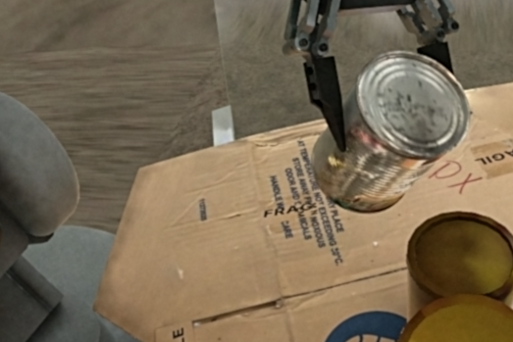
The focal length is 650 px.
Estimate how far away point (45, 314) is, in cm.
68.9
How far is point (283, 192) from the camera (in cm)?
66.4
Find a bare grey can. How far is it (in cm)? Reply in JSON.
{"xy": [397, 145], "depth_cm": 37.4}
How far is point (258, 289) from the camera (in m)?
0.59
